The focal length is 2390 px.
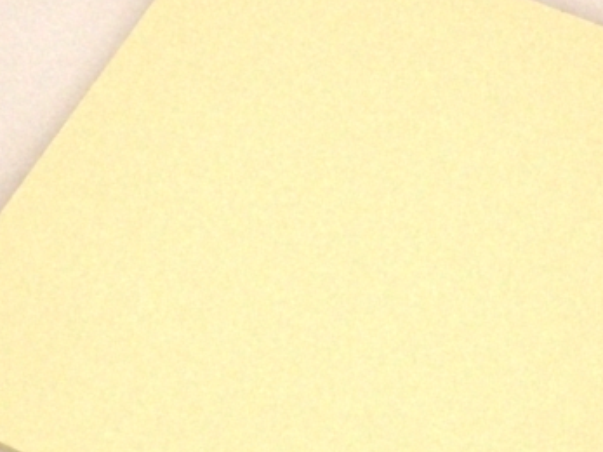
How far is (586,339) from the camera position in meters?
0.696

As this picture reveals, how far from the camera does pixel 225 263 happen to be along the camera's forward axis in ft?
2.380

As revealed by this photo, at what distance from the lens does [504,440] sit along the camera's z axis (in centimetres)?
68.1

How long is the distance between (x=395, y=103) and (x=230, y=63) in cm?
5.6

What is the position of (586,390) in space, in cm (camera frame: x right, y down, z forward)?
(8.2, 4.7, 68.7)

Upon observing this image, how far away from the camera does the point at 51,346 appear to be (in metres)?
0.717

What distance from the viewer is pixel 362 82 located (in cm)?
75.6

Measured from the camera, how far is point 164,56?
0.771 m

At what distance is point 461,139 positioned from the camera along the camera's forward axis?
2.428ft

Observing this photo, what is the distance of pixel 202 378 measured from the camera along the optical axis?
0.705 m

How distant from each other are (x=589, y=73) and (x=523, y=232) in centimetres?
6.2

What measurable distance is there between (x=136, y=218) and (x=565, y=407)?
148 mm

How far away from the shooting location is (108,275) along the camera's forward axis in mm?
728

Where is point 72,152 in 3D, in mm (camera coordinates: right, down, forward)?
(-72, -23, 755)

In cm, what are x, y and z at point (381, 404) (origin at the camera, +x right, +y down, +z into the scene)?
(2.3, 5.2, 69.3)

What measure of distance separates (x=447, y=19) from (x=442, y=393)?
0.448 ft

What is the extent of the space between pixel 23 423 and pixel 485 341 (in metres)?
0.137
